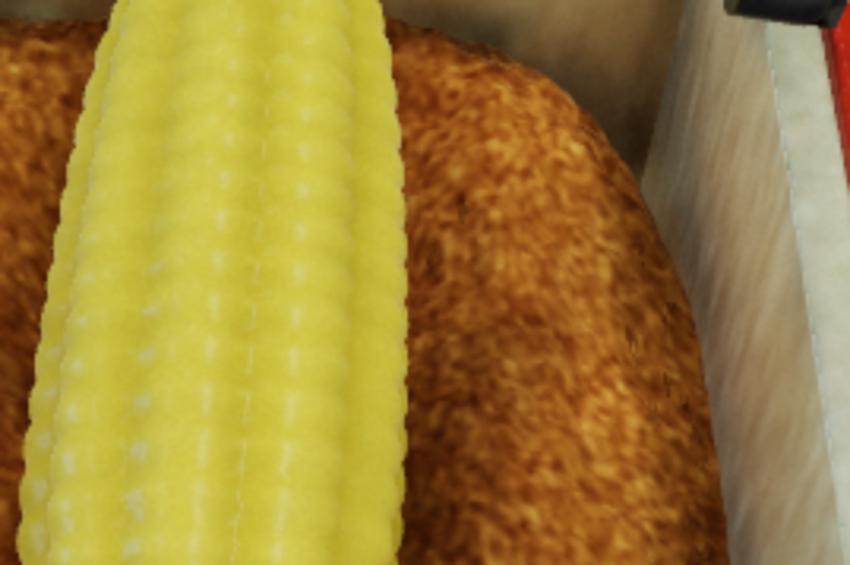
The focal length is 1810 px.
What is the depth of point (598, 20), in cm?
20.9
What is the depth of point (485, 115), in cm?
20.0
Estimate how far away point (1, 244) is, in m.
0.184
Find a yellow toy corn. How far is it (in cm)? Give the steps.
Pixel: (285, 333)
Edge pixels: (41, 325), (403, 339)
Span in pixels = √((403 - 41)² + (339 - 325)²) = 362 px
Real span ≈ 3.3 cm
Depth = focal length × real span / span in pixels = 1810 × 3.3 / 362 = 16.5 cm
